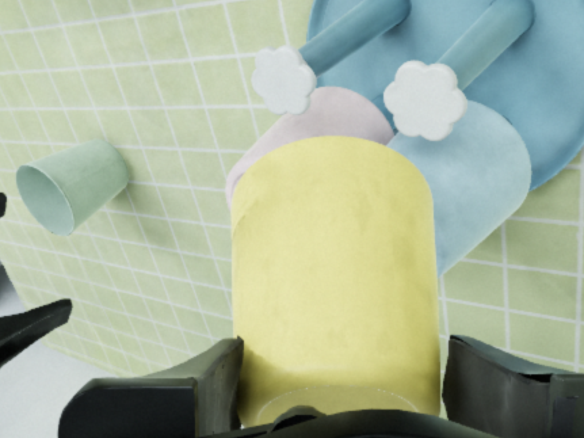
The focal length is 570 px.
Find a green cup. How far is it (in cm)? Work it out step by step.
Pixel: (87, 185)
Opposite edges: (30, 212), (111, 145)
Apparent size = sqrt((111 - 30)**2 + (212 - 145)**2) = 105 px
Physical size ~ 10.2 cm
Depth = focal length * physical size / apparent size = 570 * 10.2 / 105 = 55.4 cm
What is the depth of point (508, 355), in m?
0.142
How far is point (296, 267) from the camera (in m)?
0.160
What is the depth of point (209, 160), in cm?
50.7
